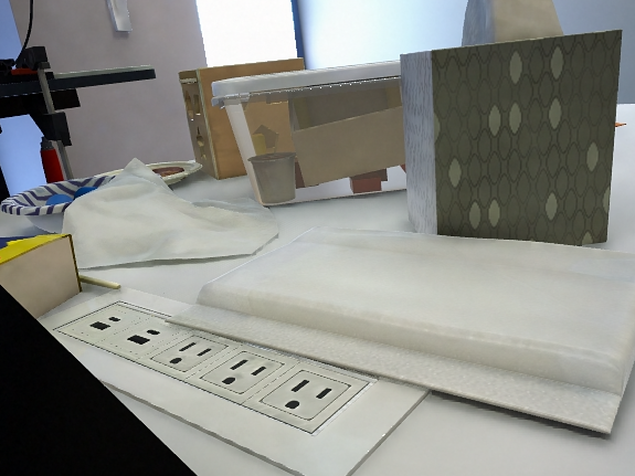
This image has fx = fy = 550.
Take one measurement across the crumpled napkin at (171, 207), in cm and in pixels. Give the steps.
Actual size ≈ 18.3 cm
Edges: (64, 217), (253, 201)
Apparent size = √((253 - 64)² + (217 - 201)²) = 190 px
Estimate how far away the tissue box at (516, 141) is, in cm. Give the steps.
Actual size ≈ 14.4 cm
Edges: (404, 147), (615, 136)
Apparent size = √((615 - 404)² + (147 - 136)²) = 211 px
Depth = focal length × actual size / apparent size = 550 × 14.4 / 211 = 37.5 cm
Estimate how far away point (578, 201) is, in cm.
35.4
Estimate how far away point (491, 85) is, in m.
0.33
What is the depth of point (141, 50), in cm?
196.1
